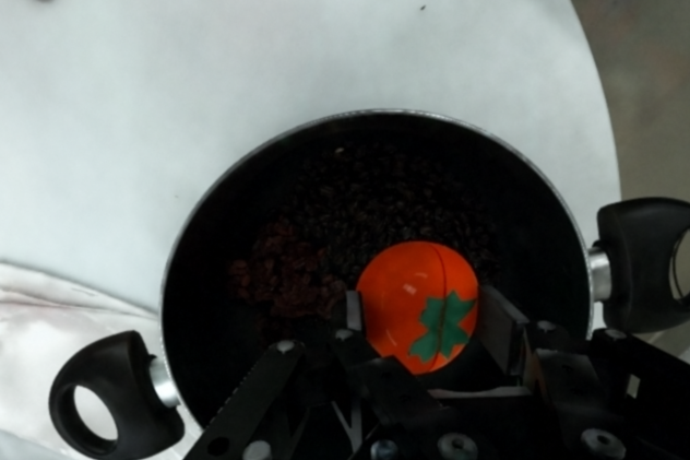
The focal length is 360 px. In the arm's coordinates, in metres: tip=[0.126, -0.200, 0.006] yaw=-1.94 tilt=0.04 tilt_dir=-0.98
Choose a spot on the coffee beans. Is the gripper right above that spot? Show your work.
Coffee beans: pixel (307, 169)
Where the gripper would land: (406, 287)
Gap right in the image ≈ -0.054 m
Gap up in the image ≈ 0.055 m
Image right, in the arm's axes = (cos(yaw), sin(yaw)) = (cos(-1.94), sin(-1.94)) = (-0.361, -0.933)
Image up, in the arm's axes = (-sin(yaw), cos(yaw)) = (0.933, -0.361)
Move = gap right * image right + gap up * image up = -0.054 * (-0.361, -0.933) + 0.055 * (0.933, -0.361) = (0.071, 0.031) m
Target = tip + move = (0.126, -0.200) + (0.071, 0.031) = (0.197, -0.169) m
Distance to move = sqrt(0.071^2 + 0.031^2) = 0.077 m
Lined up (within 0.02 m)? 0.077 >= 0.02, so no
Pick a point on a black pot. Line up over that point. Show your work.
Black pot: pixel (200, 365)
Where the gripper would land: (406, 287)
Gap right in the image ≈ -0.129 m
Gap up in the image ≈ -0.064 m
Image right, in the arm's axes = (cos(yaw), sin(yaw)) = (cos(-1.94), sin(-1.94)) = (-0.361, -0.933)
Image up, in the arm's axes = (-sin(yaw), cos(yaw)) = (0.933, -0.361)
Move = gap right * image right + gap up * image up = -0.129 * (-0.361, -0.933) + (-0.064) * (0.933, -0.361) = (-0.013, 0.143) m
Target = tip + move = (0.126, -0.200) + (-0.013, 0.143) = (0.113, -0.057) m
Distance to move = sqrt((-0.013)^2 + 0.143^2) = 0.144 m
Lined up before moving (within 0.02 m)? 0.144 >= 0.02, so no
